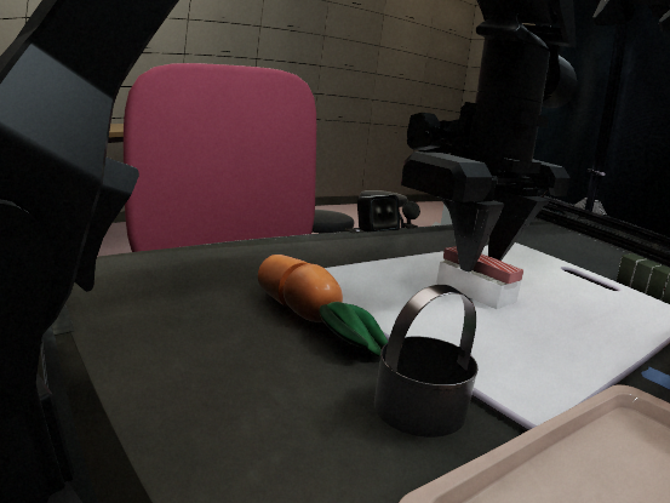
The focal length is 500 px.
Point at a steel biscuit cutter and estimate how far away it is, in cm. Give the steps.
Pixel: (439, 390)
Edge pixels: (419, 436), (439, 284)
Span in the image = √((439 - 419)² + (436 - 284)²) = 153 px
Physical span ≈ 8.2 cm
Distance = focal length × physical span / span in the image = 500 × 8.2 / 153 = 26.8 cm
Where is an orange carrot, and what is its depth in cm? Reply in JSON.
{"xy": [309, 297], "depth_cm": 35.7}
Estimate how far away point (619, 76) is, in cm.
90.1
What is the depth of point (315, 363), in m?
0.325
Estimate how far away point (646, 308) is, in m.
0.497
